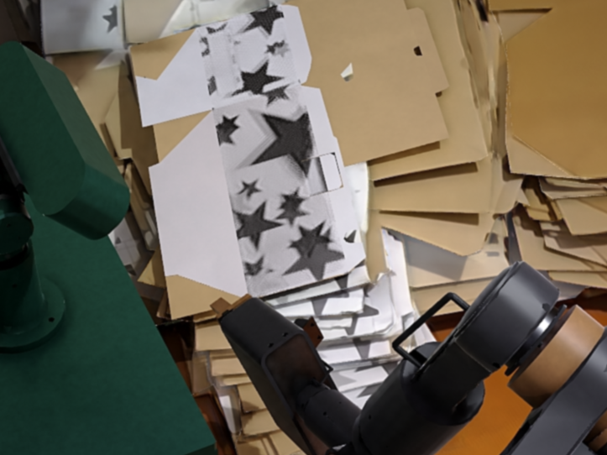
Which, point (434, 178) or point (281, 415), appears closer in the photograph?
point (281, 415)

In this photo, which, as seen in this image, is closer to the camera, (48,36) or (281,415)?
(281,415)

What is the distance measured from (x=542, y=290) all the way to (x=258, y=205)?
715 millimetres

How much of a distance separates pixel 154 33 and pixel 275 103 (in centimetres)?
22.6

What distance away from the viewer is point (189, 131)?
167.7 cm

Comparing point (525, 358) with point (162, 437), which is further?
point (162, 437)

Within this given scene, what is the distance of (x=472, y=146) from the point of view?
1613mm

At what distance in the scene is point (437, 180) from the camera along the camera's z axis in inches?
63.83

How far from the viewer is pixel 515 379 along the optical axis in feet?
2.98

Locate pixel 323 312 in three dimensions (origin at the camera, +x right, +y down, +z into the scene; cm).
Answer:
(2.0, 8.6, 151.6)

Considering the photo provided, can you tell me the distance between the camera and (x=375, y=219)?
1.60m

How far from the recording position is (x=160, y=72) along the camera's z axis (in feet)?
5.73

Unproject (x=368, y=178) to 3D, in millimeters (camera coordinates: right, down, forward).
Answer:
(68, -52, 1588)

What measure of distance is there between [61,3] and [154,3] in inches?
4.43

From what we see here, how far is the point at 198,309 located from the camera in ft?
4.98

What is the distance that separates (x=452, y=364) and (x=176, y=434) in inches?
7.16

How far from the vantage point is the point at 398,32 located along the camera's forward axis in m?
1.71
